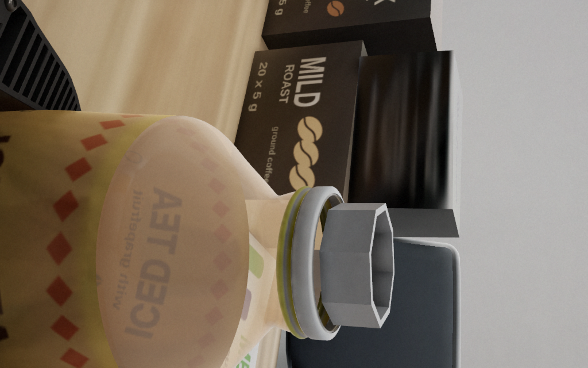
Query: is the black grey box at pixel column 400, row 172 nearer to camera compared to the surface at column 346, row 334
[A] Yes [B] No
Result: A
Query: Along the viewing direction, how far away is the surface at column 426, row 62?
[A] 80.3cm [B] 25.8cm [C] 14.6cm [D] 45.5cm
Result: D
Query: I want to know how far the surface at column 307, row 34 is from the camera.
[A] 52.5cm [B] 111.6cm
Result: A
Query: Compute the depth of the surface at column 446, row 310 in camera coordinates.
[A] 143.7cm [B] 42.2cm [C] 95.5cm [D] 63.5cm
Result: A
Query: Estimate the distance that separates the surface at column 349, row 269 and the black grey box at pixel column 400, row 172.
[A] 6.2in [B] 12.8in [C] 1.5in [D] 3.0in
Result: B
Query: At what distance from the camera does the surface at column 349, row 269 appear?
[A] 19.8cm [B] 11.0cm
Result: B
